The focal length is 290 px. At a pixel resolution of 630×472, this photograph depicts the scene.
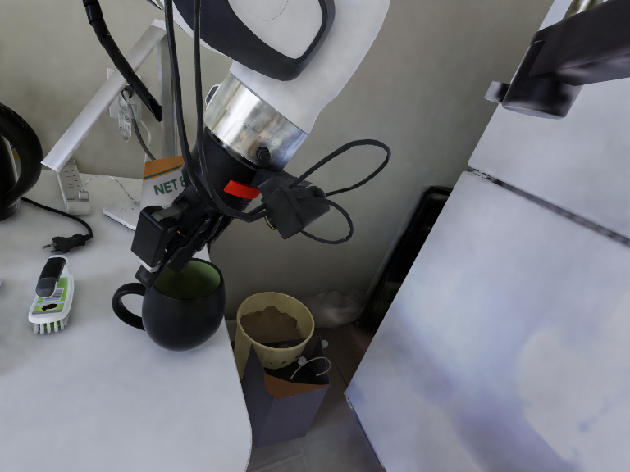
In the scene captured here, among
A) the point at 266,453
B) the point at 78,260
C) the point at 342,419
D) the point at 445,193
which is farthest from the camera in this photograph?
the point at 445,193

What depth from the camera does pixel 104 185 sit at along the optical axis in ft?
2.432

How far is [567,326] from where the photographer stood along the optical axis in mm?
563

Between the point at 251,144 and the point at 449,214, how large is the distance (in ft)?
2.240

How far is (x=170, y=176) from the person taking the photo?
1.781 ft

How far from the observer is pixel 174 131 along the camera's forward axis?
65.1 cm

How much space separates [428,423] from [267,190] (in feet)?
2.946

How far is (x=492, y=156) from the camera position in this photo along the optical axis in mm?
692

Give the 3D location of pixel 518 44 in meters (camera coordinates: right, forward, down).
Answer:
(0.778, 1.124, -0.731)

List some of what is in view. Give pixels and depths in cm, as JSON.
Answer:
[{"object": "scrubbing brush", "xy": [52, 279], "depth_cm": 37.5}, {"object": "black power cord", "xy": [61, 247], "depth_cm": 50.1}, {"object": "black mug", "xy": [179, 306], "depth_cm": 35.3}]

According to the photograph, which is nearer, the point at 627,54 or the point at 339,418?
the point at 627,54

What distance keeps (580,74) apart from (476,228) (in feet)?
2.161

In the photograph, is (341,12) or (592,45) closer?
(592,45)

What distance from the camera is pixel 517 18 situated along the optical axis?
1.059m

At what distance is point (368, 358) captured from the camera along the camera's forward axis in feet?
3.501

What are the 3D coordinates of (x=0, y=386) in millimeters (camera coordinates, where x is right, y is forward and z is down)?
(-342, 320, 163)

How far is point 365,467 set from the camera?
1.053 metres

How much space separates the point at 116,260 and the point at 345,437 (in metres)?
1.049
